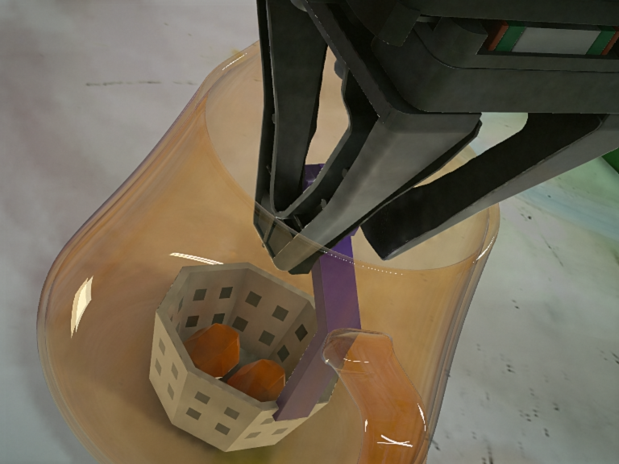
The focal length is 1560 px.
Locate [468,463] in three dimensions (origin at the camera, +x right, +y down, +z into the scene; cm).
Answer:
(4.4, 6.4, 42.8)

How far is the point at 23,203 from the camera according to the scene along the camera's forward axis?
0.432 metres

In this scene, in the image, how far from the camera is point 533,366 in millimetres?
471

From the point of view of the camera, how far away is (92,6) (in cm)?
51.6

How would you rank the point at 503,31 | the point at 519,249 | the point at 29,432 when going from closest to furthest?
the point at 503,31 → the point at 29,432 → the point at 519,249

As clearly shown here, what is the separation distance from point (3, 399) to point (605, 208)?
0.256 metres

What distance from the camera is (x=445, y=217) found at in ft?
1.136

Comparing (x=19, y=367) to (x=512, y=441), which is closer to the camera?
(x=19, y=367)

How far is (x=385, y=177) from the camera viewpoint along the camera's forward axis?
30.5 cm

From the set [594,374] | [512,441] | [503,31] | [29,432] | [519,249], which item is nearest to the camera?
[503,31]

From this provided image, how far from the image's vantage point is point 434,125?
28.5 centimetres

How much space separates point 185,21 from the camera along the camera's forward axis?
0.532 meters

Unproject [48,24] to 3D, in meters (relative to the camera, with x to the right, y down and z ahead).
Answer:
(-0.083, -0.066, 0.498)

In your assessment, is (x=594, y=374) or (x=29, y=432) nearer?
(x=29, y=432)

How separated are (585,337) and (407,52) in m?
0.233

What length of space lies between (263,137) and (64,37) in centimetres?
17.3

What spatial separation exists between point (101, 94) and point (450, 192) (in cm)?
17.1

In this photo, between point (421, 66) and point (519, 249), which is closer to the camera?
point (421, 66)

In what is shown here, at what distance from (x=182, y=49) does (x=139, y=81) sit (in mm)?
29

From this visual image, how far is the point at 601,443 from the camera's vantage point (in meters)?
0.457

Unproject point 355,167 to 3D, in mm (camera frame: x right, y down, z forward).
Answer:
(9, -12, 300)

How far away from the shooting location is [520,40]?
0.914ft

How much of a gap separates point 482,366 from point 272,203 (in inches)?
5.48
